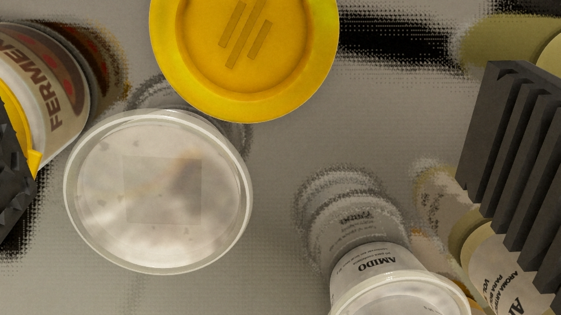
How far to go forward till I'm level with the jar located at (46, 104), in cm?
6.7 centimetres
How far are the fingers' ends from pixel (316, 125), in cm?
12.0 centimetres
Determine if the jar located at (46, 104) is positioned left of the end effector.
Yes
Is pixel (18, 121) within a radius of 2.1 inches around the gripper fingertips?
No
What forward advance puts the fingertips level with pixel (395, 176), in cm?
9.8 centimetres
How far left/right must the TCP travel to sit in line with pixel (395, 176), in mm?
Right: 69 millimetres
